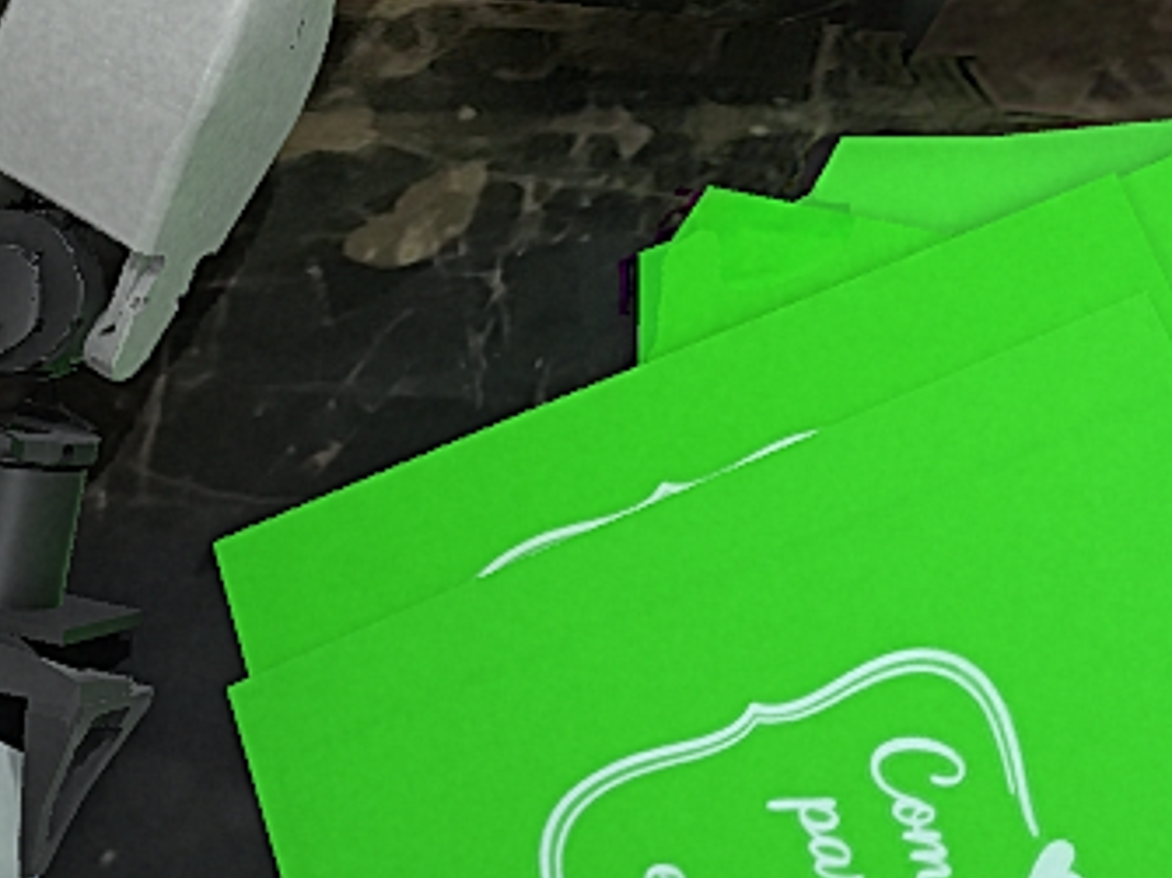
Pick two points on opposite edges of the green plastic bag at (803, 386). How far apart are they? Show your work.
True size: about 40.0 cm
Endpoints: (220, 568), (1164, 274)
Size in the image = sqrt((1164 - 220)^2 + (568 - 274)^2) = 989 px
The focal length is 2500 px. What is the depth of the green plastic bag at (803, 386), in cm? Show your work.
Distance = focal length * true size / size in the image = 2500 * 40.0 / 989 = 101.1 cm
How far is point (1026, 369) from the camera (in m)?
0.998
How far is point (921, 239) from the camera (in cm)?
103.3
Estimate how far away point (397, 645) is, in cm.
98.8
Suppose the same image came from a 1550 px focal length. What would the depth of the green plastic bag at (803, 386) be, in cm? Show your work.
Distance = focal length * true size / size in the image = 1550 * 40.0 / 989 = 62.7 cm
